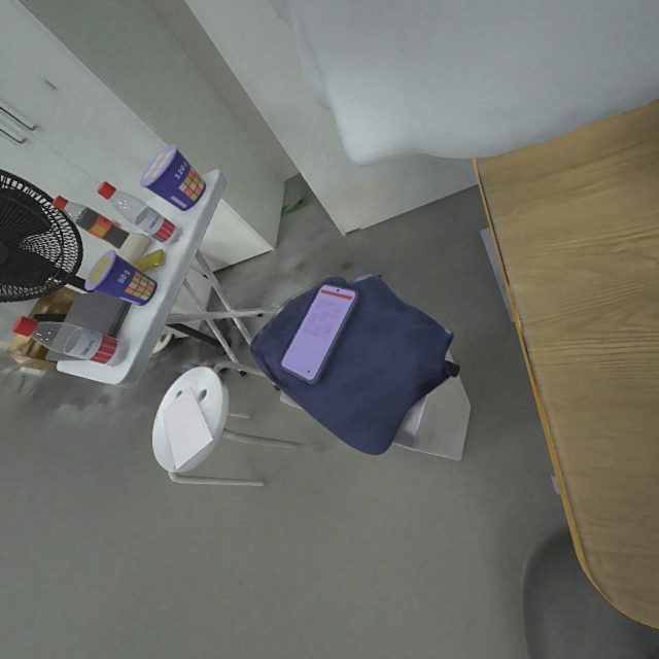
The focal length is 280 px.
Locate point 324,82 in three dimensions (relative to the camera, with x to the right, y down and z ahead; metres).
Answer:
(-0.002, -0.123, 0.139)

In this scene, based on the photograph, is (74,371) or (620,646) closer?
(620,646)

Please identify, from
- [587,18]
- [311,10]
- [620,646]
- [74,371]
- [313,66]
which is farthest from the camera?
[74,371]

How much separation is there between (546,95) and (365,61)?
72 millimetres

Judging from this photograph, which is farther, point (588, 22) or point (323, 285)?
point (323, 285)

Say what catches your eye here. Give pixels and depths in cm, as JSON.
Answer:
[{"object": "standing fan", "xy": [14, 256], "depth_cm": 80.0}, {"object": "folding table", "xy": [144, 323], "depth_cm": 63.1}, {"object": "purple smartphone", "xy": [332, 309], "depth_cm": 44.2}, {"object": "food tub", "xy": [166, 169], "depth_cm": 67.3}]

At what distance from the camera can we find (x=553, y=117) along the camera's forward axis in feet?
0.309

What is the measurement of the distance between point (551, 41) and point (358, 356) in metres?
0.343

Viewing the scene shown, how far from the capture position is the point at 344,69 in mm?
126

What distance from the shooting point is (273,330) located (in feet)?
1.652

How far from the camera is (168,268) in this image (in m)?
0.686

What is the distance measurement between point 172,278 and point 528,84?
2.354 ft

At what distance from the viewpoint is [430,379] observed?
14.17 inches

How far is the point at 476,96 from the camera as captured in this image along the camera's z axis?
0.102 meters

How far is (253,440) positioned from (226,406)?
0.424 feet

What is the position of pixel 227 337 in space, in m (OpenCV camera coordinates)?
(-0.592, 0.045, 1.609)

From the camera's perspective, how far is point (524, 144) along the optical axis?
107 mm

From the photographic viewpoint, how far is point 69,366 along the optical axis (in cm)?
74.3
